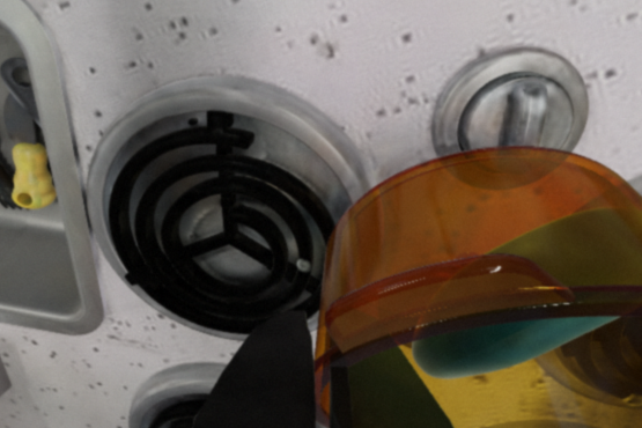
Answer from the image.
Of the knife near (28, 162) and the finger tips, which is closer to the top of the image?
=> the knife near (28, 162)
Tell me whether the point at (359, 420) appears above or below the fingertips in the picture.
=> below
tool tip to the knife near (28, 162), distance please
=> 23.8 centimetres
